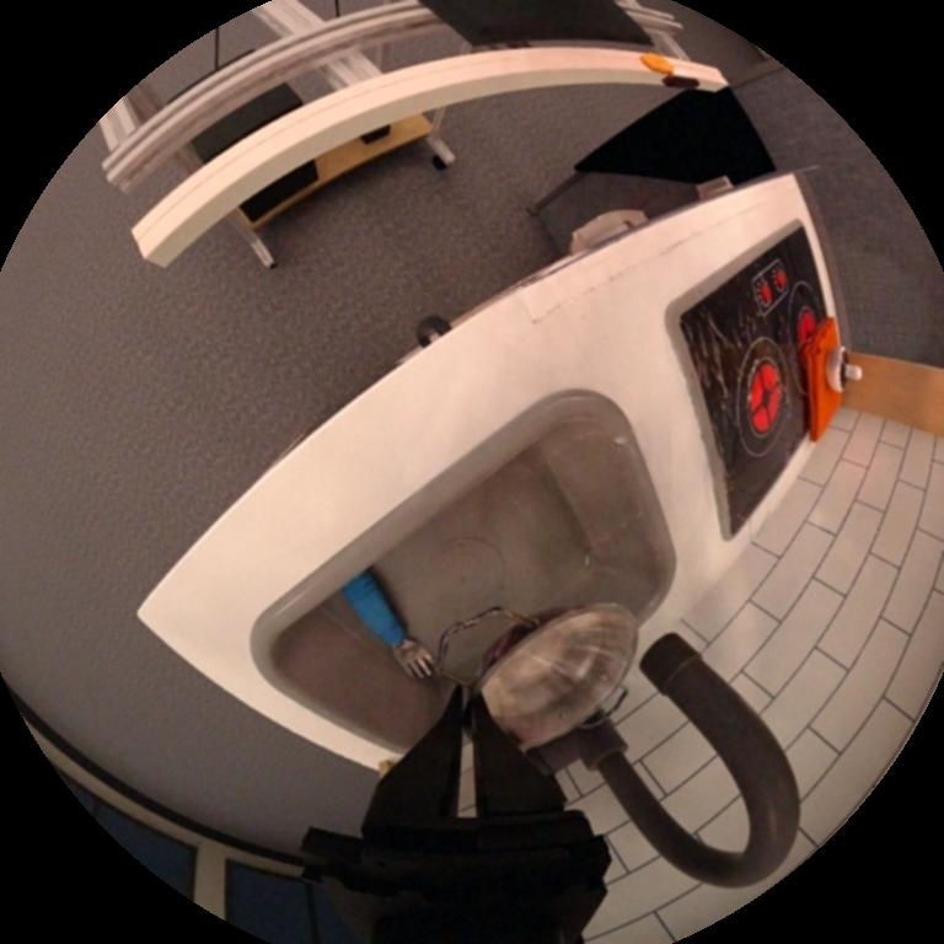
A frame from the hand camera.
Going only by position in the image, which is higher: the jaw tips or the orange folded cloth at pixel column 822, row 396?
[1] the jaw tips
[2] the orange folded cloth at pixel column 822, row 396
[2]
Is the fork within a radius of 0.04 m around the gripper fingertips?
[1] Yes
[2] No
[2]
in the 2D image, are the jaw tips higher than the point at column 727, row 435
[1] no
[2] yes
[1]
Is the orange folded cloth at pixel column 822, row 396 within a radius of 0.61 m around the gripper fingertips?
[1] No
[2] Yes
[2]
